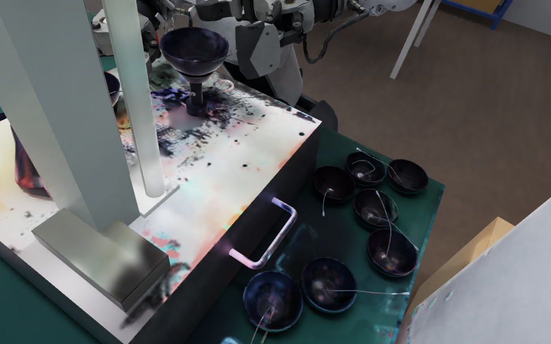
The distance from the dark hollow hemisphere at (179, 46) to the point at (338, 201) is 34.1 centimetres.
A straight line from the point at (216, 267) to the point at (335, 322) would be 19.7 centimetres long.
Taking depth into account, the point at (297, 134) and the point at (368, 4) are 18.3 centimetres apart.
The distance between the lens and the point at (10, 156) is 35.3 centimetres.
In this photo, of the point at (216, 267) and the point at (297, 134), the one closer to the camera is the point at (216, 267).
